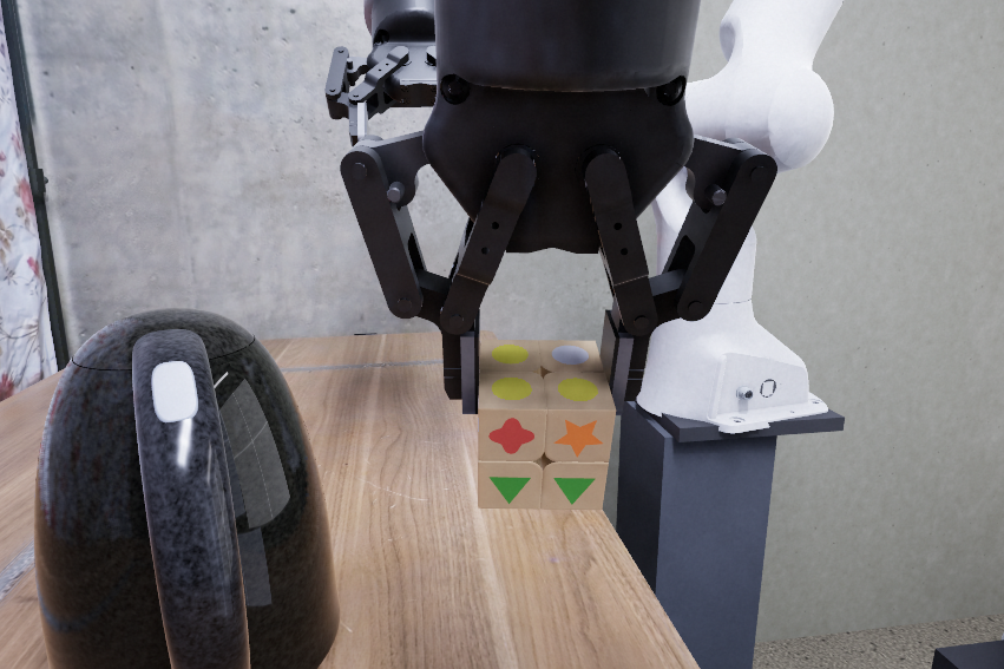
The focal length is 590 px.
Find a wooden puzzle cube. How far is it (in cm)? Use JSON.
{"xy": [519, 417], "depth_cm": 21.1}
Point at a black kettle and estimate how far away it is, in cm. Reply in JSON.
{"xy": [162, 397], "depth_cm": 25.3}
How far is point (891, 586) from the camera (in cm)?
152.4
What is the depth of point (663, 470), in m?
0.688
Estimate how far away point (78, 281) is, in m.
1.095
